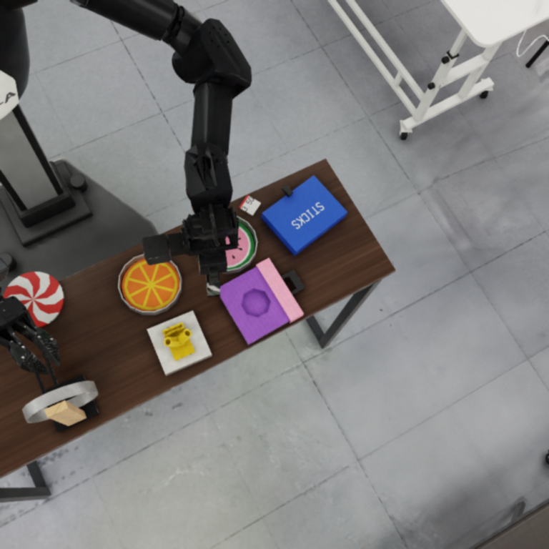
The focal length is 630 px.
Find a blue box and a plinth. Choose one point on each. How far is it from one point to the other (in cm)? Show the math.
Blue box: at (289, 222), depth ≈ 150.0 cm
Plinth: at (163, 356), depth ≈ 138.2 cm
Difference across the image ≈ 41.3 cm
Depth difference = 150.0 − 138.2 = 11.8 cm
Total distance = √(difference across the image² + depth difference²) = √(41.3² + 11.8²) = 43.0 cm
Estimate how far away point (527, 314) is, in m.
2.487
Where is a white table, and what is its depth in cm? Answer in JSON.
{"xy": [492, 21], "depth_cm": 204.6}
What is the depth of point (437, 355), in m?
2.400
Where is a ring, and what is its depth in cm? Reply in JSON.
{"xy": [68, 391], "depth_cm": 118.7}
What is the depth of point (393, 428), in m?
2.297
